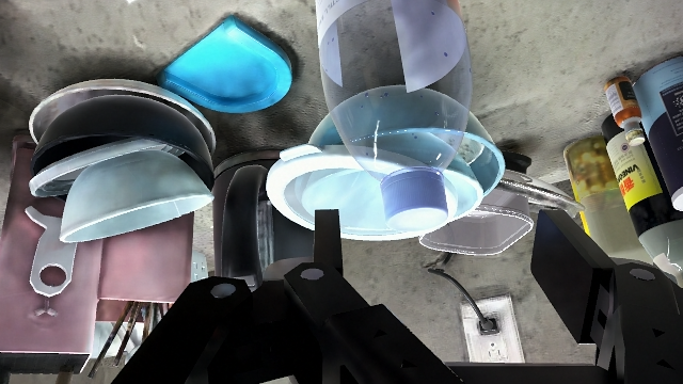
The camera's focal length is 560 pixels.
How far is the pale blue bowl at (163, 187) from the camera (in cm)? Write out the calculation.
Physical size ≈ 12.3 cm
Opposite edges: (64, 210), (197, 173)
Apparent size = sqrt((197 - 64)^2 + (210 - 173)^2) = 138 px
Depth = focal length * physical size / apparent size = 560 * 12.3 / 138 = 49.9 cm
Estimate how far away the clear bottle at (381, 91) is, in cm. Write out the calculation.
Physical size ≈ 7.3 cm
Opposite edges: (324, 96), (472, 85)
Apparent size = sqrt((472 - 324)^2 + (96 - 85)^2) = 148 px
Depth = focal length * physical size / apparent size = 560 * 7.3 / 148 = 27.6 cm
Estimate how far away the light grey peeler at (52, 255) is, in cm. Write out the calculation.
Physical size ≈ 8.6 cm
Opposite edges: (50, 216), (55, 295)
Apparent size = sqrt((55 - 50)^2 + (295 - 216)^2) = 79 px
Depth = focal length * physical size / apparent size = 560 * 8.6 / 79 = 61.0 cm
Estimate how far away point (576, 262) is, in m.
0.138
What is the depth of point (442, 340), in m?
0.804
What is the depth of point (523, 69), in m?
0.575
